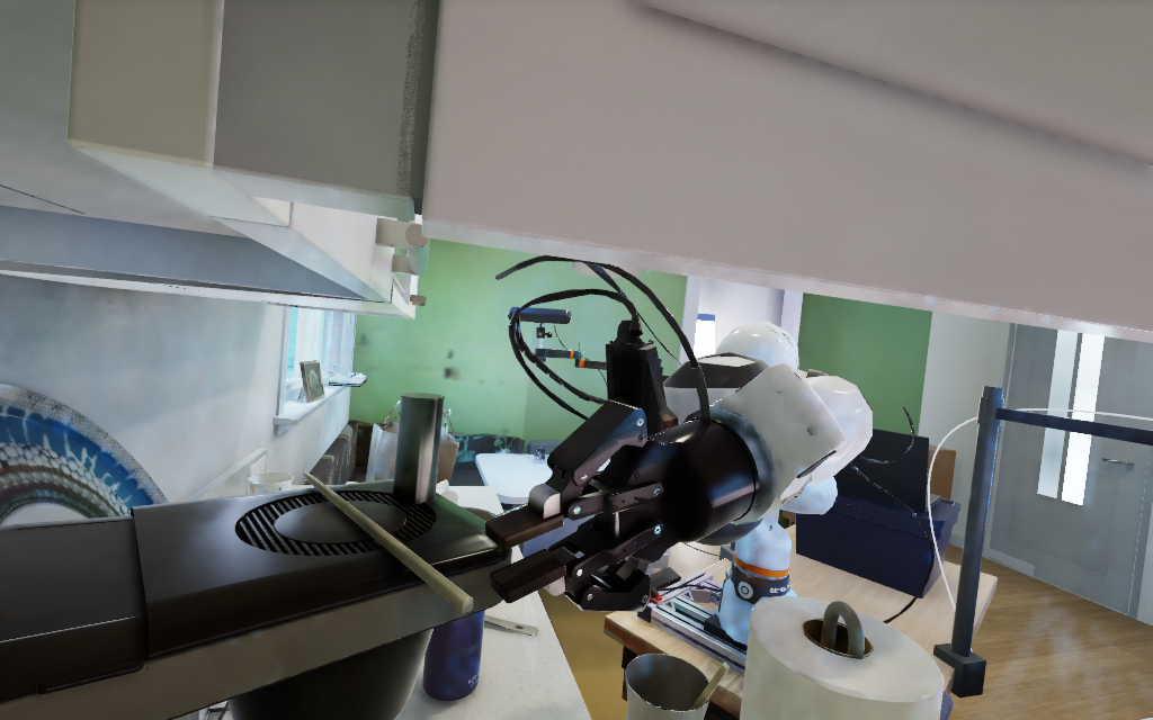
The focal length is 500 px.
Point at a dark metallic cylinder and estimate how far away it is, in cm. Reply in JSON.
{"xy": [422, 437], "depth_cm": 36.9}
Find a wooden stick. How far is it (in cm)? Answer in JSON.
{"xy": [384, 538], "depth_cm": 28.7}
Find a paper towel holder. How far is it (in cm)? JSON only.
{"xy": [856, 637], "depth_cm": 32.1}
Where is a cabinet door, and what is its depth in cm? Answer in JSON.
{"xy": [622, 132], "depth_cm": 10.1}
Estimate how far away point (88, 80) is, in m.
0.076
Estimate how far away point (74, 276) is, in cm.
44.2
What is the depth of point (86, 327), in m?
0.636
